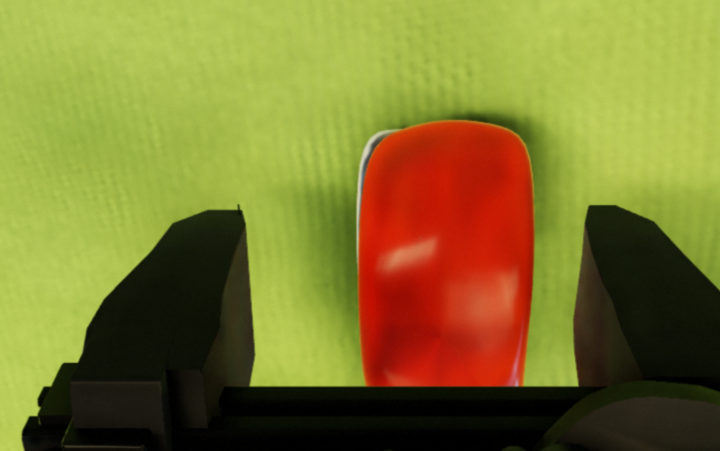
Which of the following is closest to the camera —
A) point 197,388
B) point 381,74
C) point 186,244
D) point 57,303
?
point 197,388

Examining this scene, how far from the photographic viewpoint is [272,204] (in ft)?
0.64

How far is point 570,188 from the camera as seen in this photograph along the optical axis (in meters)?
0.19

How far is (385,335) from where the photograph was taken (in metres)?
0.17

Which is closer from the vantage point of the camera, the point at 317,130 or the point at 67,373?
the point at 67,373

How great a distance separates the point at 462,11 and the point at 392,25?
0.01 meters

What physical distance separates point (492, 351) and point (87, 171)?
0.08 meters

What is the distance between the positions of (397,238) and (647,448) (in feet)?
0.19

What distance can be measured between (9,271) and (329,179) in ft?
0.21

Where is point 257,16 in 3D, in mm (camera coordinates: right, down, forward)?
(-17, -35, 180)

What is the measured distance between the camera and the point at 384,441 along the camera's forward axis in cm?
13.4

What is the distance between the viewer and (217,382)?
0.14 m

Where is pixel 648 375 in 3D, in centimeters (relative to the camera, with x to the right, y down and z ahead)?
(3.4, 1.8, 12.8)

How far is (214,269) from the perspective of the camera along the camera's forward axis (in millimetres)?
152

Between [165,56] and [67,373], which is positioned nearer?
[67,373]

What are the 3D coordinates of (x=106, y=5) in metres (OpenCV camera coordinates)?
(-0.042, -0.037, 0.180)

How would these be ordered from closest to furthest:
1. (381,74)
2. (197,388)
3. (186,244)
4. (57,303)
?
(197,388)
(186,244)
(381,74)
(57,303)

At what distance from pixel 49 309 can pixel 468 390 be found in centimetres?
10.1

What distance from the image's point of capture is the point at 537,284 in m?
0.20

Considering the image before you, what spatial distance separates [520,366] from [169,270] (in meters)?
0.06

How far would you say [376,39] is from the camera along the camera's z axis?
0.591ft

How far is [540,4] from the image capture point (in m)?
0.18

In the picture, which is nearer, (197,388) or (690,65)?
(197,388)
